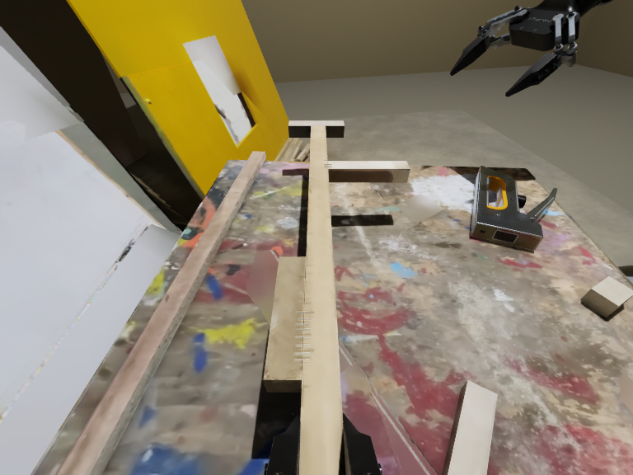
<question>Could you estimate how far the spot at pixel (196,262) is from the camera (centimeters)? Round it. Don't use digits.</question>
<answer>Thirty-six centimetres</answer>
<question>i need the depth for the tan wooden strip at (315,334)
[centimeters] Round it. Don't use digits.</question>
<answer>Twenty centimetres</answer>
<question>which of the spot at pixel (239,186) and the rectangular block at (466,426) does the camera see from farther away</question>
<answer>The spot at pixel (239,186)</answer>
